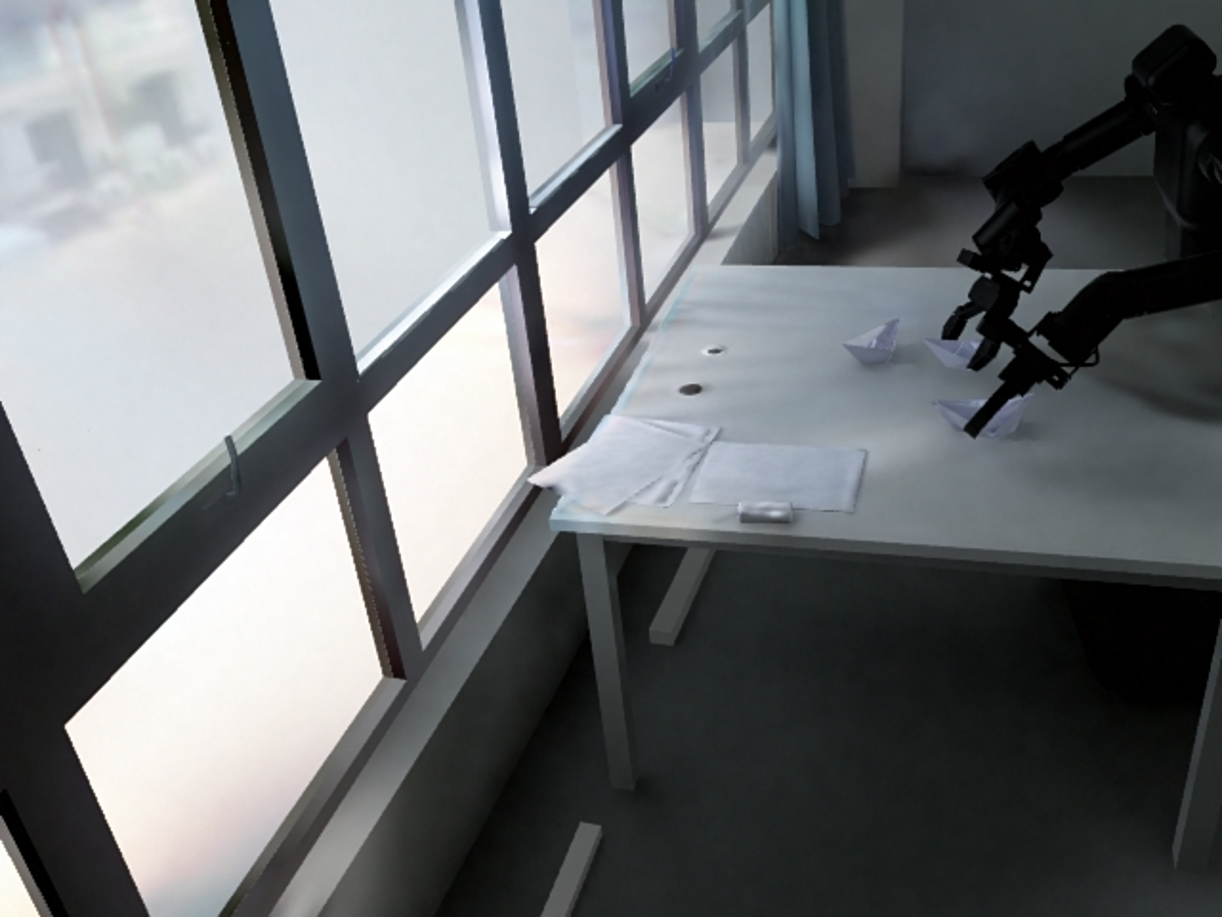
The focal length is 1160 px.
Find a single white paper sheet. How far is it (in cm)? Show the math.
Position in the image: (772, 467)
Edge pixels: (701, 471), (858, 480)
Apparent size = sqrt((858 - 701)^2 + (480 - 471)^2) = 157 px
Real size ≈ 29.1 cm
Depth = focal length * real size / apparent size = 1160 * 29.1 / 157 = 215.0 cm
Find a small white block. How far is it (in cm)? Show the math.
Position in the image: (781, 509)
Edge pixels: (737, 511), (792, 511)
Apparent size = 792 - 737 = 55 px
Real size ≈ 9.5 cm
Depth = focal length * real size / apparent size = 1160 * 9.5 / 55 = 200.4 cm
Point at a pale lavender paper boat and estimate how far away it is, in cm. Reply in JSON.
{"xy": [955, 354], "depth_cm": 231.7}
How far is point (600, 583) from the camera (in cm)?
218.6
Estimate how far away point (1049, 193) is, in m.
2.447
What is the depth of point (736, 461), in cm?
218.8
